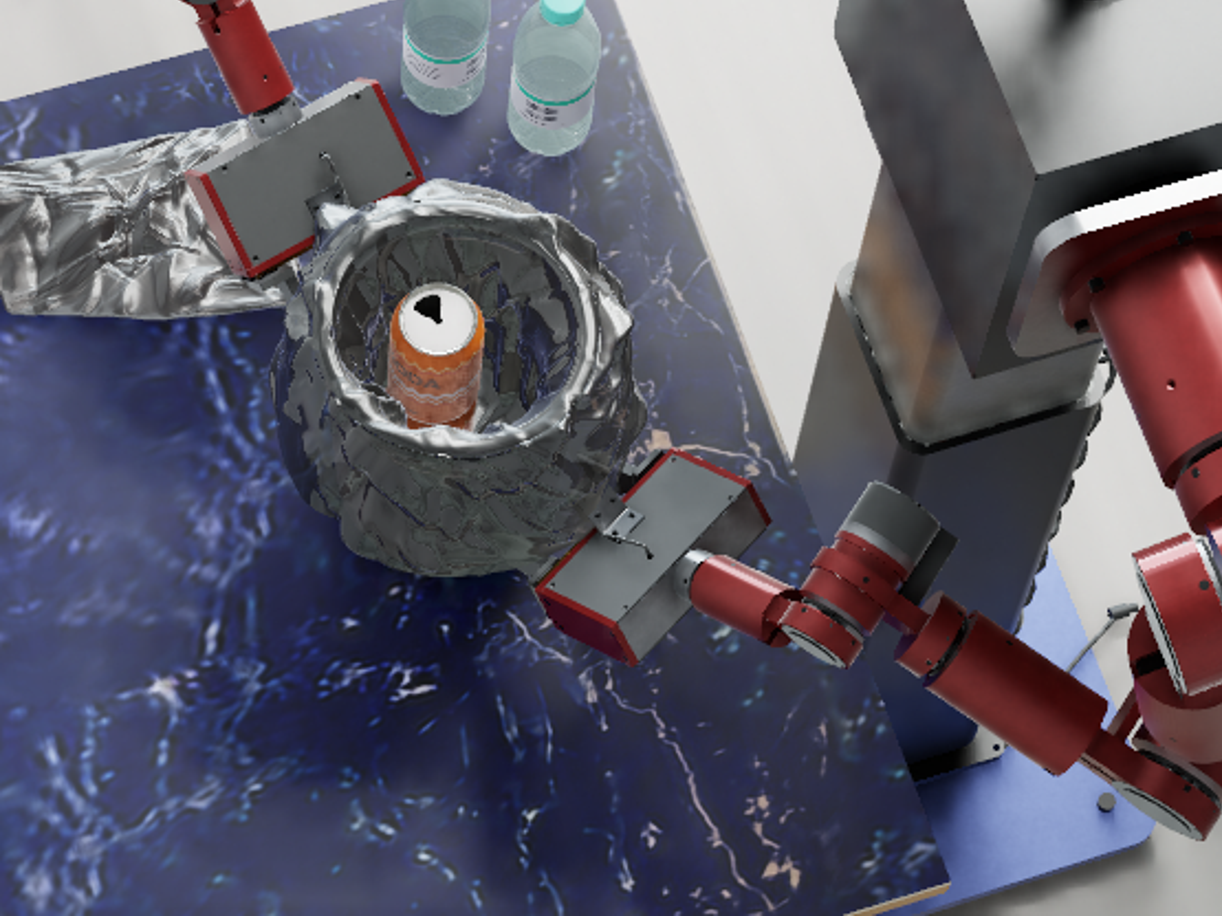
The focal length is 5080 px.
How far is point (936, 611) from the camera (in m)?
3.44
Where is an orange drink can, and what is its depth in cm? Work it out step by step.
Position in the image: (443, 379)
Edges: (390, 349), (481, 355)
Size in the image = sqrt((481 - 390)**2 + (355 - 349)**2) = 91 px
True size ~ 6.4 cm
Depth = focal length * true size / size in the image = 5080 * 6.4 / 91 = 357.3 cm
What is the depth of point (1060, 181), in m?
3.22
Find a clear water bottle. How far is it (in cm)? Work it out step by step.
Position in the image: (551, 115)
Edges: (511, 75), (594, 86)
Size in the image = sqrt((594 - 511)**2 + (86 - 75)**2) = 84 px
True size ~ 6.2 cm
Depth = focal length * true size / size in the image = 5080 * 6.2 / 84 = 375.0 cm
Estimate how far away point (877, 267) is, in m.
3.71
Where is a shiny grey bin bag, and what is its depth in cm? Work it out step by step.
Position in the image: (586, 395)
Edges: (422, 185), (489, 572)
Size in the image = sqrt((489 - 422)**2 + (572 - 185)**2) = 393 px
True size ~ 27.6 cm
Depth = focal length * true size / size in the image = 5080 * 27.6 / 393 = 356.8 cm
